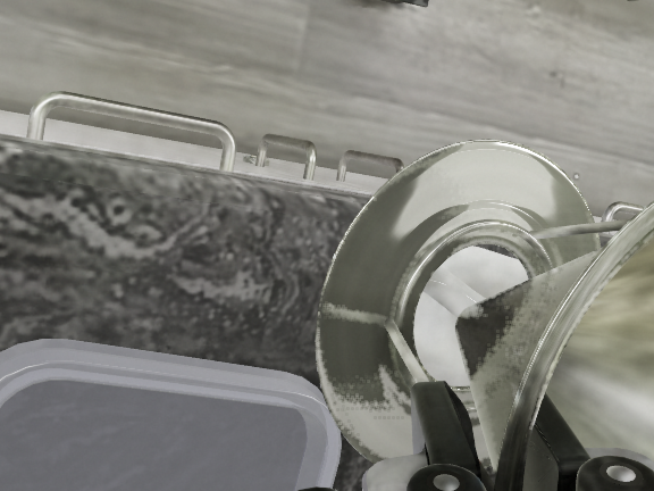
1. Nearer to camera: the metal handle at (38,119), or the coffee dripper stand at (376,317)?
Closer: the coffee dripper stand
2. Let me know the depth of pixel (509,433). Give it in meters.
Maybe 0.127 meters.
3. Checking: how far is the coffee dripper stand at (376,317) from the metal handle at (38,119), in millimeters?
approx 253 millimeters
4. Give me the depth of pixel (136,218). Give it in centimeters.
I'd say 29.4 centimeters.
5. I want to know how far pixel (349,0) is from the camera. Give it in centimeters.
Roughly 126.3 centimeters.
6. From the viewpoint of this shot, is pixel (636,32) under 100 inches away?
yes
